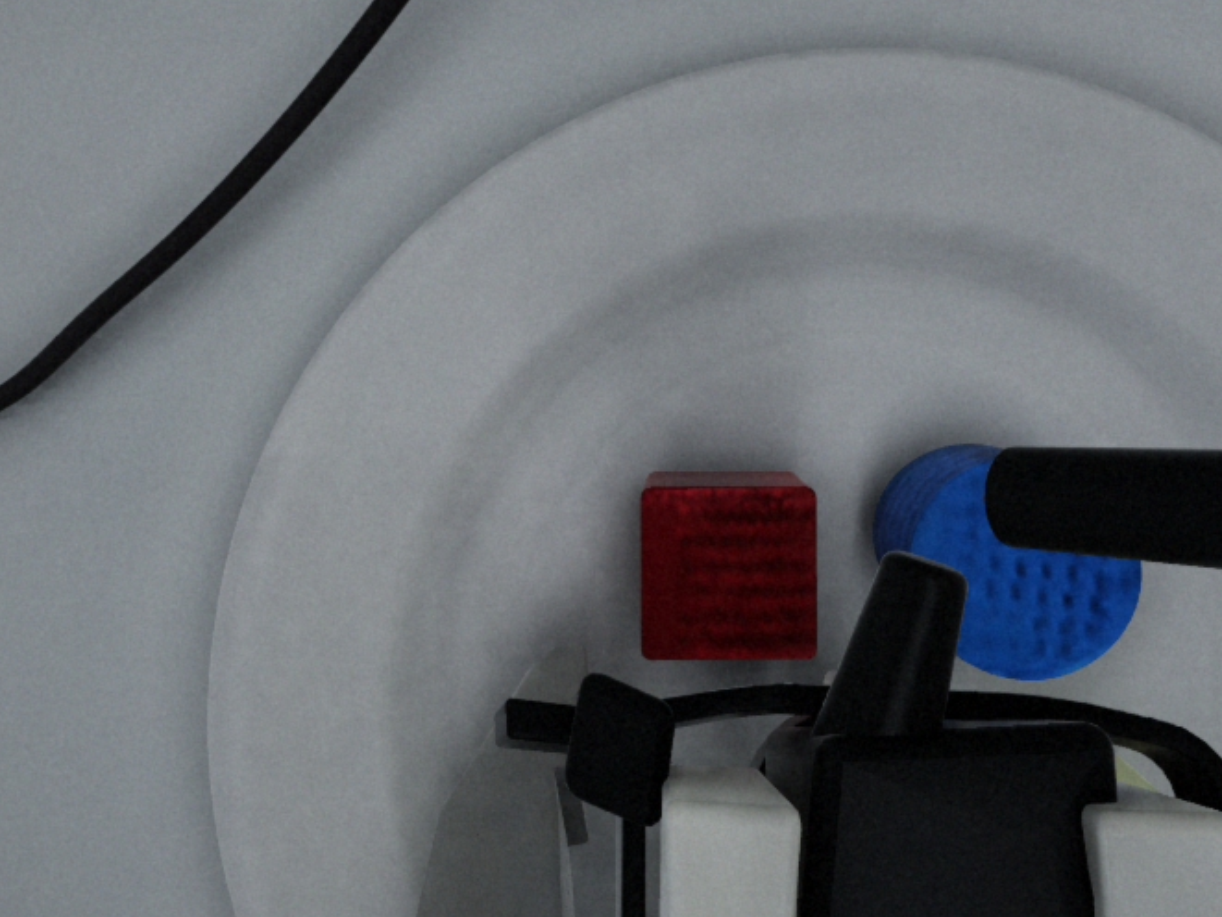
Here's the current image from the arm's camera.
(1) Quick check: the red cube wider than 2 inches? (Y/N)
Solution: N
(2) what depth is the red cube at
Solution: 4.2 inches
